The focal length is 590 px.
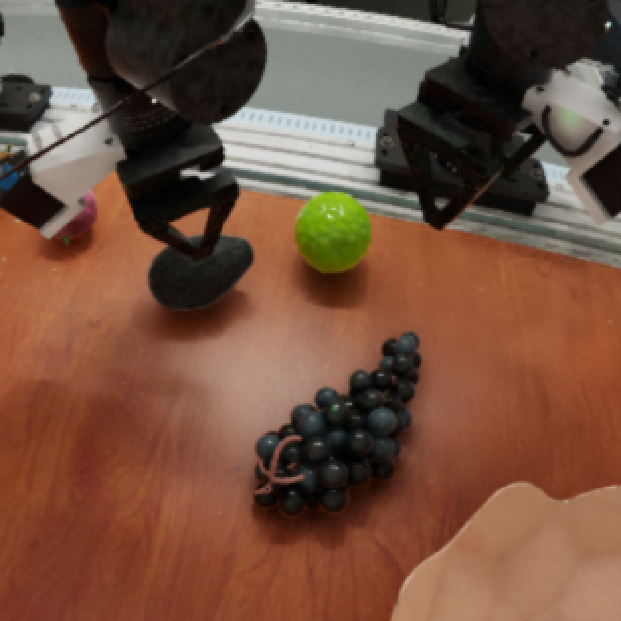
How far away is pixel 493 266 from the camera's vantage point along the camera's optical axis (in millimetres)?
577

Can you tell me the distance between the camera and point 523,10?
0.728ft

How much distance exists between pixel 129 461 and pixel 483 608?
268 mm

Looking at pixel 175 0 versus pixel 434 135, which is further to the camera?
pixel 434 135

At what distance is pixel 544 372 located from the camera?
19.74 inches

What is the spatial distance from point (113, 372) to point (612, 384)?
437mm

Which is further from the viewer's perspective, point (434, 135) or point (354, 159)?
point (354, 159)

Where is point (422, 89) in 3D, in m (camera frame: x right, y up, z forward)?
(0.072, 0.129, 0.339)

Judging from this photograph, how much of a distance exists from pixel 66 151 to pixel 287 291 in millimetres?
246

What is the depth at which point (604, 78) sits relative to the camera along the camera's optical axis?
92.7cm

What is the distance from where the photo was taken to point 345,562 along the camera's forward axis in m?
0.382

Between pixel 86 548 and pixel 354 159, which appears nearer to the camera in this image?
pixel 86 548

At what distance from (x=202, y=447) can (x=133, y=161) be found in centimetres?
21.0

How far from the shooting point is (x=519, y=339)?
20.54 inches

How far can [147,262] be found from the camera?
0.529m

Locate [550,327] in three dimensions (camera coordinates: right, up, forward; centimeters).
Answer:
(22.9, -1.8, 53.5)

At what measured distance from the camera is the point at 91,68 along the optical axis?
0.296m
